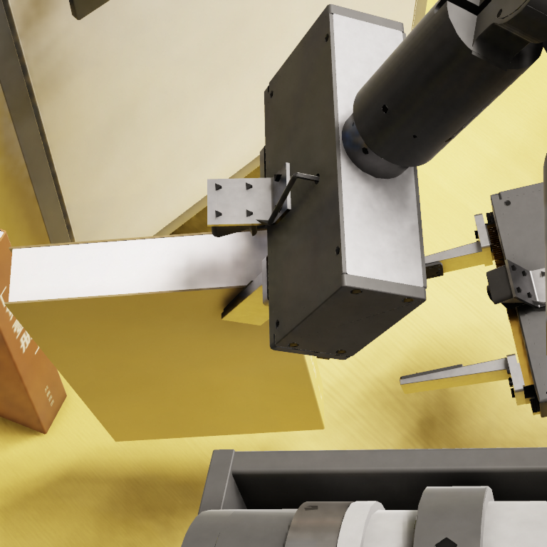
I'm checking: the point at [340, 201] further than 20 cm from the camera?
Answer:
yes
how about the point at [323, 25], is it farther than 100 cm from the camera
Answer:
no
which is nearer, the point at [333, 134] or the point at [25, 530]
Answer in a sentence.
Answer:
Of the point at [25, 530] and the point at [333, 134], the one nearer the lens is the point at [333, 134].
